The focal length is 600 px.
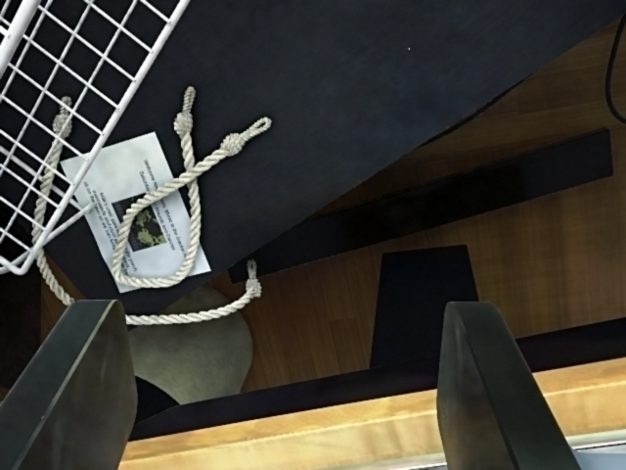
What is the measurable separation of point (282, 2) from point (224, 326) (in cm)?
74.2

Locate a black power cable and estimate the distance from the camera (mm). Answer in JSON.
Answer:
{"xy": [622, 24], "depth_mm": 965}

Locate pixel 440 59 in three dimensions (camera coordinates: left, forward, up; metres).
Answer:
(-0.128, 0.608, 0.177)

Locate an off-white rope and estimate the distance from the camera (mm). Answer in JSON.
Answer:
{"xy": [182, 120], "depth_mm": 651}

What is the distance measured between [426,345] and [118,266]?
40.2cm

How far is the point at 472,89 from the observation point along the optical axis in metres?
0.614

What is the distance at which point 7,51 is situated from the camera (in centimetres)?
26.7

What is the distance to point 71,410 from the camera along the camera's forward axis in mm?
69

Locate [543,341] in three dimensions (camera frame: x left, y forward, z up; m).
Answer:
(-0.185, 0.486, -0.085)

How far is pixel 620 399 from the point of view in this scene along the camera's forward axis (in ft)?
1.327

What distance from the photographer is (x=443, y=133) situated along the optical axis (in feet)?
3.532

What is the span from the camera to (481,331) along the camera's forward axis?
0.077m

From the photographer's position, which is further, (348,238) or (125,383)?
(348,238)

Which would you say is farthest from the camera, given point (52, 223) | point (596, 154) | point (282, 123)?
point (596, 154)

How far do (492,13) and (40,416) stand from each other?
1.991ft

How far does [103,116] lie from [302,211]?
250 millimetres

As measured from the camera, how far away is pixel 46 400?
0.065m

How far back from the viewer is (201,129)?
672mm

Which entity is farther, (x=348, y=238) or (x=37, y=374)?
(x=348, y=238)
